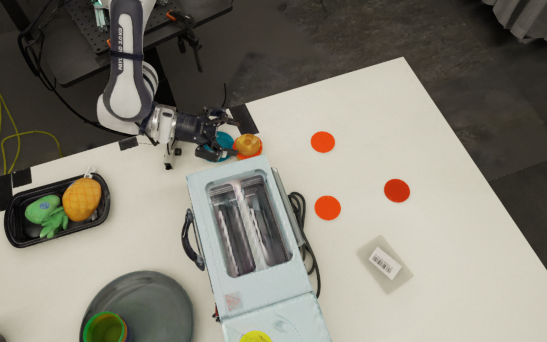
**Question:** Distance from point 119,19 to the burger bun at 252,145? A rough figure will do.
**Answer:** 43 cm

**Question:** Distance from the red-orange disc at 397,190 to point 121,164? A rough figure will do.
**Answer:** 74 cm

**Question:** Distance from the plush pineapple at 84,198 to the cable at 41,9? A rough figure will do.
**Answer:** 71 cm

**Question:** Distance from the stacked coloured cups at 113,334 to the translucent grey packet at 389,272? A rough figure will do.
**Answer:** 63 cm

**Question:** Distance from point 27,58 to point 197,78? A rough figure will do.
**Answer:** 96 cm

**Question:** Distance from point 122,249 to point 318,164? A rough figure will do.
**Answer:** 55 cm

**Question:** Distance of the red-orange disc at 397,190 from the lens? A rough figure will do.
**Answer:** 112 cm

**Question:** I want to know how far the translucent grey packet at 389,272 is from the camera. A rough figure will do.
**Answer:** 100 cm

